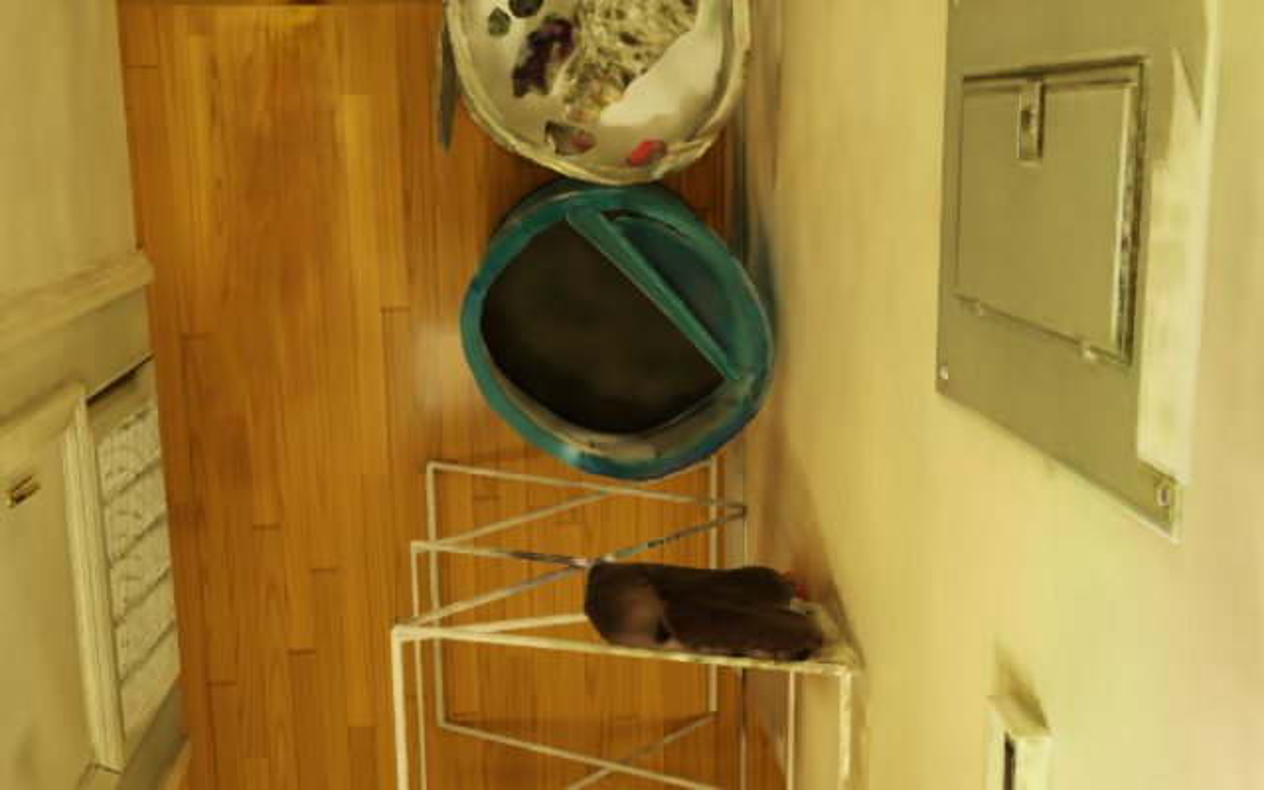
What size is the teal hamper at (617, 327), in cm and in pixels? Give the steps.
True size ≈ 40.8 cm
Opposite edges: (515, 430), (712, 233)
Size in pixels = √((712 − 515)² + (430 − 233)²) = 279 px
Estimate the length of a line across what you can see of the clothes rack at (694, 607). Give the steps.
True size ≈ 56.4 cm
Opposite edges: (395, 622), (832, 622)
Size in pixels = 832 − 395 = 437 px
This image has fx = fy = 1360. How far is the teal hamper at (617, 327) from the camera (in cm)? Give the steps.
Depth = focal length × true size / size in pixels = 1360 × 40.8 / 279 = 198.9 cm
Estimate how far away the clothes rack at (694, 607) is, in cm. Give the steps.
Depth = focal length × true size / size in pixels = 1360 × 56.4 / 437 = 175.5 cm
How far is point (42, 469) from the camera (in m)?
1.865
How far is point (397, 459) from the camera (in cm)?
252.0
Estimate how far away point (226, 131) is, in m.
2.375
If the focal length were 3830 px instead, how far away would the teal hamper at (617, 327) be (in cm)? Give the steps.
Depth = focal length × true size / size in pixels = 3830 × 40.8 / 279 = 560.1 cm
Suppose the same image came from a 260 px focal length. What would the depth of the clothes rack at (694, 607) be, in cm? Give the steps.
Depth = focal length × true size / size in pixels = 260 × 56.4 / 437 = 33.6 cm
